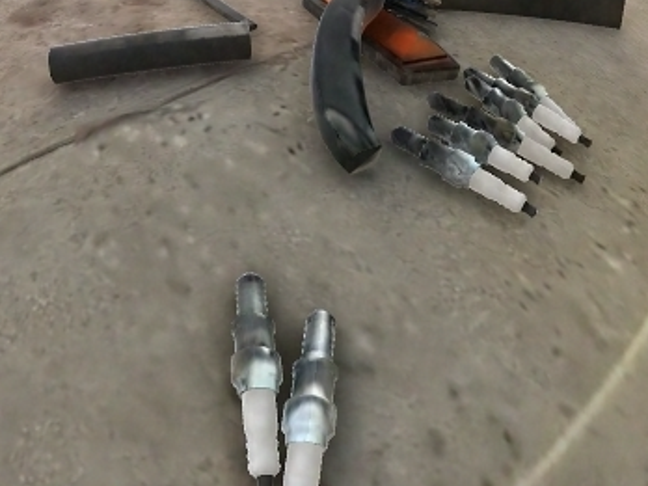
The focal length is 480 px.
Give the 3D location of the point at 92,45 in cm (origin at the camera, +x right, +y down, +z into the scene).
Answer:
(-13.9, -11.8, 25.1)

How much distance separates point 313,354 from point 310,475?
0.04 m

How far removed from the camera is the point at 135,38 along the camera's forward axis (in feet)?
0.85

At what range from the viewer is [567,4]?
37.6 cm

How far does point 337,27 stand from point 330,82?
5.2cm

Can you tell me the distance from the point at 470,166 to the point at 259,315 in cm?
12.4

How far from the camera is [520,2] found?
1.217 ft

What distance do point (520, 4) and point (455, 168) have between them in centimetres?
25.5

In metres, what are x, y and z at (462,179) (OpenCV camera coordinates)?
(0.067, -0.029, 0.226)

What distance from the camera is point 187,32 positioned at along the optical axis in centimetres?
26.5

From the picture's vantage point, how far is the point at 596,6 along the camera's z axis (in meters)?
0.38

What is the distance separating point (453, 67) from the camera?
288 millimetres

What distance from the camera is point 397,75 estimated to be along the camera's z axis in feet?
0.93

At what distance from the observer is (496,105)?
265mm

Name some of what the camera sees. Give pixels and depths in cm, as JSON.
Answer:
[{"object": "spark plug", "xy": [317, 373], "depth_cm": 15.6}, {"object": "dark short pipe", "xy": [164, 45], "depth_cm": 26.1}, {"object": "black wire brush", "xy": [332, 71], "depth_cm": 23.6}]
